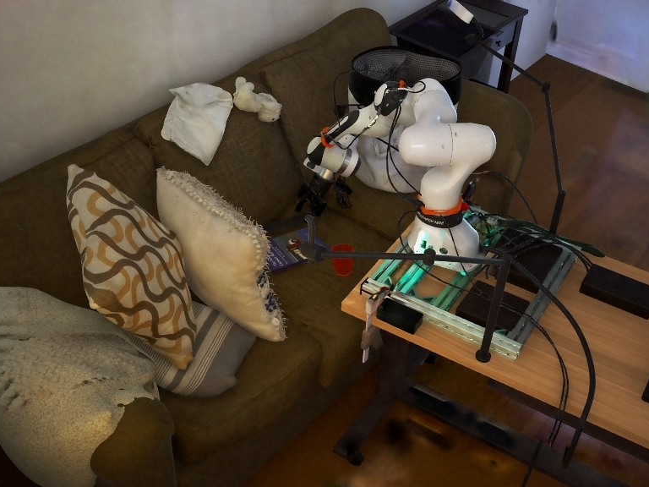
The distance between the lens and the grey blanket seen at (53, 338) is 2.01 m.
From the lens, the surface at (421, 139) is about 2.06 m away.
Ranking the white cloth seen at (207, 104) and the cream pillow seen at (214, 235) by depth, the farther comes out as the white cloth.
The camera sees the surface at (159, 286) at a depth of 2.09 m.
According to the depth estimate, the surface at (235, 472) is 2.44 m from the camera.
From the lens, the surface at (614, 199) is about 3.89 m away.
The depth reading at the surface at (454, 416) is 2.70 m.
